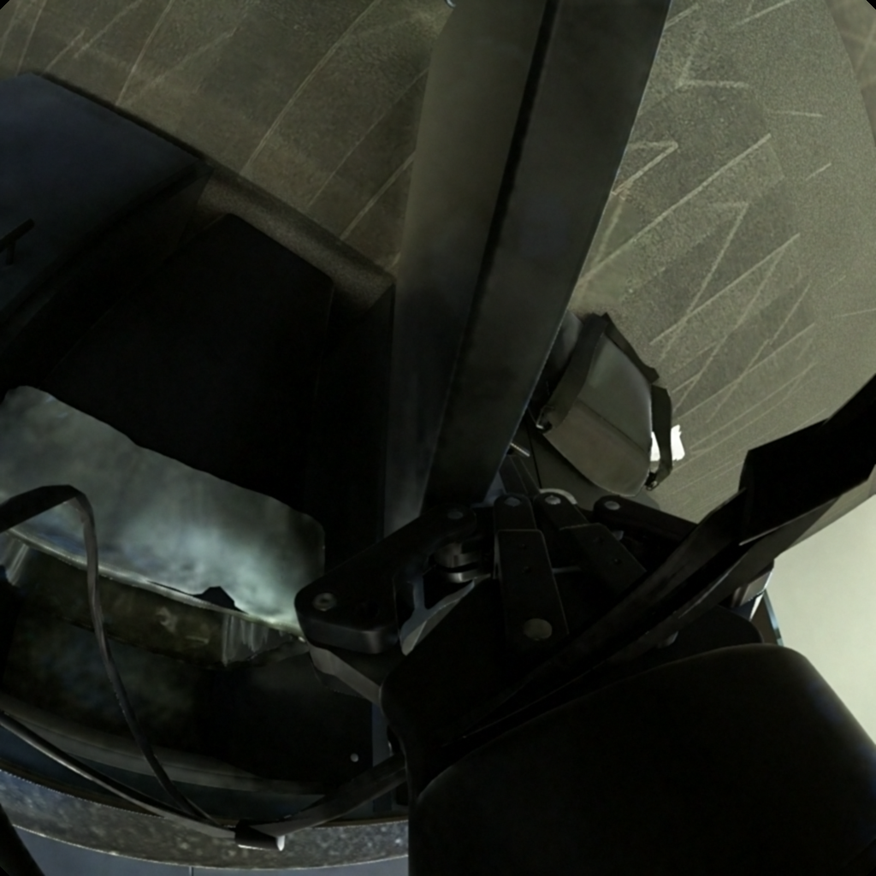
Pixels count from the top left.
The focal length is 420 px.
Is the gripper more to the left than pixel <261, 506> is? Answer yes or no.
no
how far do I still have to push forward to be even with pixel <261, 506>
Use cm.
17.6
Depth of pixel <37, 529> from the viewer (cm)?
20.6
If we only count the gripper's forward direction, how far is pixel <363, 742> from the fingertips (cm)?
4.3
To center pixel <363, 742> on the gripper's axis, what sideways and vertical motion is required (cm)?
left 9.3 / down 28.6
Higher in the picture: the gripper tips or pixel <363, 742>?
the gripper tips
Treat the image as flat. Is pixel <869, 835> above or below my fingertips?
below
